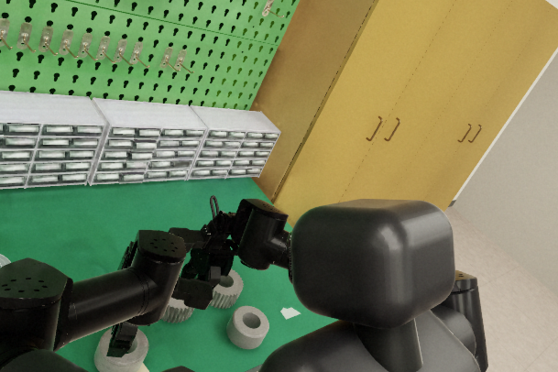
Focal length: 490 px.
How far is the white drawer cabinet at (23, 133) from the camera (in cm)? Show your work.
True size ≈ 26.1 cm
Edge pixels: (19, 187), (27, 91)
Size in pixels = sqrt((27 - 19)^2 + (187 - 91)^2) = 96 px
Distance from the camera = focal length * true size / size in pixels = 490 * 26.1 / 96 = 133.2 cm
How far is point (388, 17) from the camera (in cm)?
185.4
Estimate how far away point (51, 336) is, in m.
0.546
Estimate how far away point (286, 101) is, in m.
2.046
